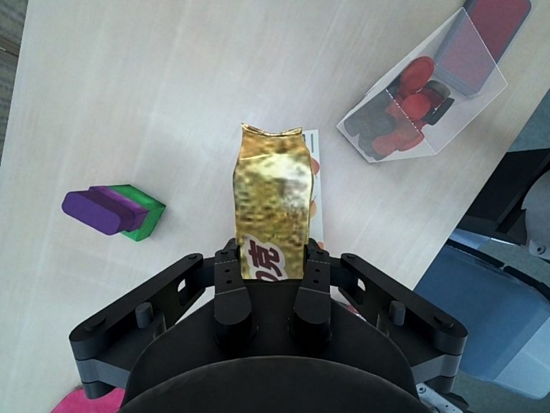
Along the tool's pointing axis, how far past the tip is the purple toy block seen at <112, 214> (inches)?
The purple toy block seen at <112, 214>: 1.5 inches.

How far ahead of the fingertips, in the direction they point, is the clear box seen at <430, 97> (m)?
Around 0.014 metres to go.

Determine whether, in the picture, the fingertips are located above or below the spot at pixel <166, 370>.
The fingertips appear above the spot at pixel <166, 370> in the picture.

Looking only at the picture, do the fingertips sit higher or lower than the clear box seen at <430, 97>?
In the picture, the fingertips appear lower than the clear box seen at <430, 97>.

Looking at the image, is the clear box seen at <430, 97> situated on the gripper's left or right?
Confirmed: right.

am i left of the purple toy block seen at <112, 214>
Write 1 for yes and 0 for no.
0

